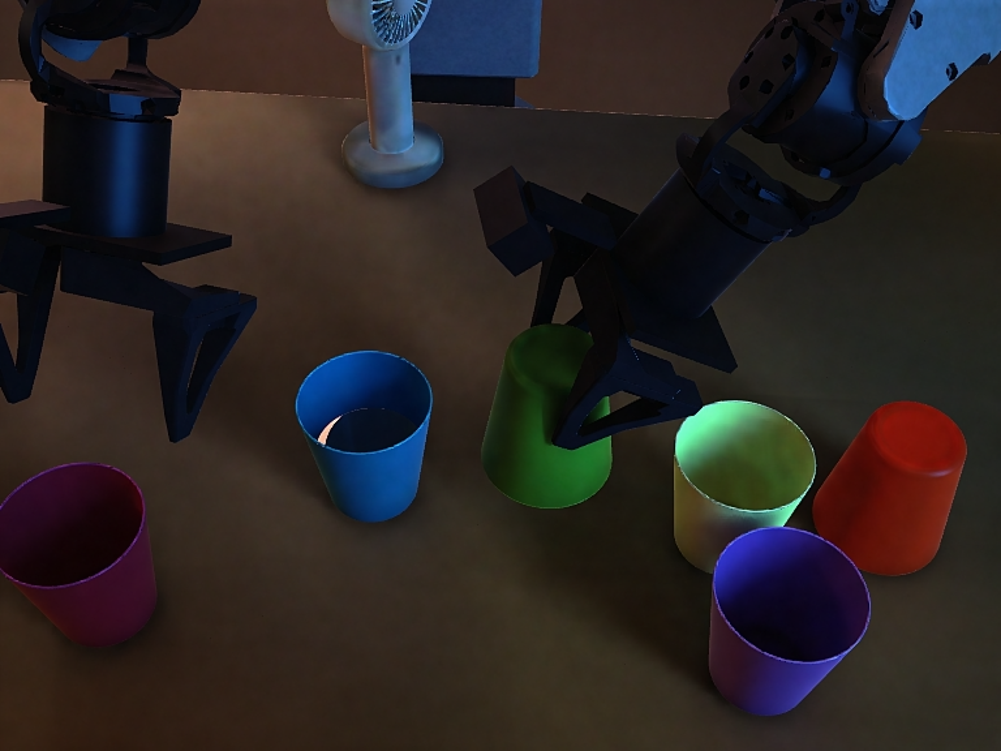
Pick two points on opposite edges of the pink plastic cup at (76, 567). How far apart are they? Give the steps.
True span ~ 10.1 cm
Edge pixels: (63, 465), (87, 646)
Span in pixels = sqrt((87 - 63)**2 + (646 - 465)**2) = 183 px
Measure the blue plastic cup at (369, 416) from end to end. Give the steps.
True span ~ 10.0 cm
Edge pixels: (343, 354), (407, 505)
Span in pixels = sqrt((407 - 343)**2 + (505 - 354)**2) = 164 px
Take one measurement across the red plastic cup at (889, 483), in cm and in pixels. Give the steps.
True span ~ 6.9 cm
Edge pixels: (845, 452), (946, 522)
Span in pixels = sqrt((946 - 845)**2 + (522 - 452)**2) = 123 px
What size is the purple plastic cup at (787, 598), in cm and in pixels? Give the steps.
True span ~ 9.8 cm
Edge pixels: (711, 677), (837, 547)
Span in pixels = sqrt((837 - 711)**2 + (677 - 547)**2) = 181 px
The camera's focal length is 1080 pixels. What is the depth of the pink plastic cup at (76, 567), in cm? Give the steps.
Depth = focal length * true span / span in pixels = 1080 * 10.1 / 183 = 59.6 cm
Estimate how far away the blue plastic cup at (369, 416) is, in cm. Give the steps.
Depth = focal length * true span / span in pixels = 1080 * 10.0 / 164 = 65.9 cm
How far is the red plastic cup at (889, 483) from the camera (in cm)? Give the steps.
Depth = focal length * true span / span in pixels = 1080 * 6.9 / 123 = 60.6 cm
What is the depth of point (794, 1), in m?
0.508
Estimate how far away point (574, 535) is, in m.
0.659
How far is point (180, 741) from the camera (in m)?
0.568
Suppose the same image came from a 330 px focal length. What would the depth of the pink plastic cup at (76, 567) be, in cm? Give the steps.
Depth = focal length * true span / span in pixels = 330 * 10.1 / 183 = 18.2 cm
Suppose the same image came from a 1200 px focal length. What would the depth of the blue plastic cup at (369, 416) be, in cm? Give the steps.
Depth = focal length * true span / span in pixels = 1200 * 10.0 / 164 = 73.2 cm
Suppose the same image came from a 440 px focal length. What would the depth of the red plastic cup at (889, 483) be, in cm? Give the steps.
Depth = focal length * true span / span in pixels = 440 * 6.9 / 123 = 24.7 cm
